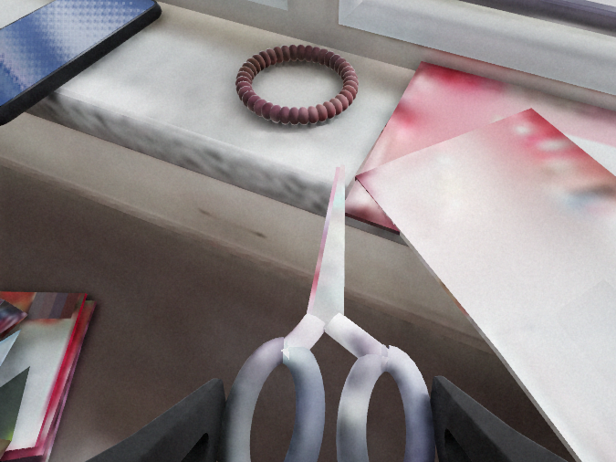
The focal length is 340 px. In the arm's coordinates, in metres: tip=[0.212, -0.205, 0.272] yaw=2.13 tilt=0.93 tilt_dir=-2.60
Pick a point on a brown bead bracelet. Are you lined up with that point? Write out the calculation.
Brown bead bracelet: pixel (255, 66)
Where the gripper would land if lowered straight down: (329, 438)
Offset right in the picture ~ -0.054 m
Offset up in the picture ~ 0.221 m
Picture right, in the arm's axes = (cos(yaw), sin(yaw)) = (cos(2.13), sin(2.13)) = (-0.531, 0.848)
Picture up, in the arm's axes = (-sin(yaw), cos(yaw)) = (-0.848, -0.531)
Move = offset right * picture right + offset up * picture up = -0.054 * (-0.531, 0.848) + 0.221 * (-0.848, -0.531) = (-0.159, -0.163) m
Goal = tip + move = (0.212, -0.205) + (-0.159, -0.163) = (0.053, -0.368) m
Length of the move = sqrt((-0.159)**2 + (-0.163)**2) = 0.228 m
Lined up (within 0.02 m)? 0.228 >= 0.02, so no
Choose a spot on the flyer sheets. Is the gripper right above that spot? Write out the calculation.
Flyer sheets: pixel (439, 89)
Where the gripper would land if lowered straight down: (329, 438)
Offset right in the picture ~ 0.074 m
Offset up in the picture ~ 0.201 m
Picture right, in the arm's axes = (cos(yaw), sin(yaw)) = (cos(2.13), sin(2.13)) = (-0.531, 0.848)
Picture up, in the arm's axes = (-sin(yaw), cos(yaw)) = (-0.848, -0.531)
Move = offset right * picture right + offset up * picture up = 0.074 * (-0.531, 0.848) + 0.201 * (-0.848, -0.531) = (-0.210, -0.044) m
Goal = tip + move = (0.212, -0.205) + (-0.210, -0.044) = (0.002, -0.249) m
Length of the move = sqrt((-0.210)**2 + (-0.044)**2) = 0.215 m
Lined up (within 0.02 m)? 0.215 >= 0.02, so no
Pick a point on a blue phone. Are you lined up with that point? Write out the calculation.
Blue phone: pixel (97, 28)
Where the gripper would land if lowered straight down: (329, 438)
Offset right in the picture ~ -0.172 m
Offset up in the picture ~ 0.260 m
Picture right, in the arm's axes = (cos(yaw), sin(yaw)) = (cos(2.13), sin(2.13)) = (-0.531, 0.848)
Picture up, in the arm's axes = (-sin(yaw), cos(yaw)) = (-0.848, -0.531)
Move = offset right * picture right + offset up * picture up = -0.172 * (-0.531, 0.848) + 0.260 * (-0.848, -0.531) = (-0.129, -0.284) m
Goal = tip + move = (0.212, -0.205) + (-0.129, -0.284) = (0.083, -0.489) m
Length of the move = sqrt((-0.129)**2 + (-0.284)**2) = 0.312 m
Lined up (within 0.02 m)? 0.312 >= 0.02, so no
